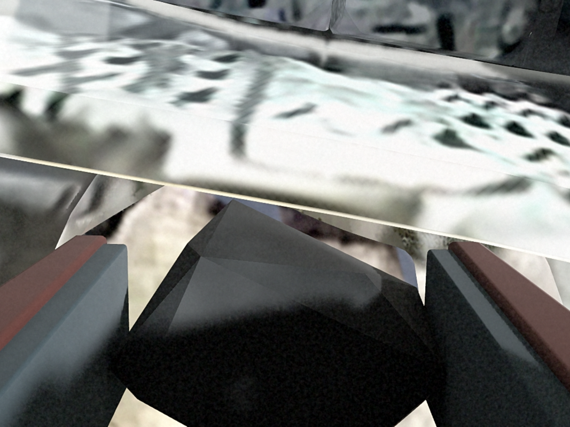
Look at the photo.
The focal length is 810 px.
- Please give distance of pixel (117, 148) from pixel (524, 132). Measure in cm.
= 14.4
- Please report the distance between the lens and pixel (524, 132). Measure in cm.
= 28.1
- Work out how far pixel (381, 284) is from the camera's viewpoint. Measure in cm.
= 9.9
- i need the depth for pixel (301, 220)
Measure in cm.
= 32.3
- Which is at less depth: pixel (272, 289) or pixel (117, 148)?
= pixel (272, 289)
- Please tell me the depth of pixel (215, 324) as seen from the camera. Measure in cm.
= 9.2
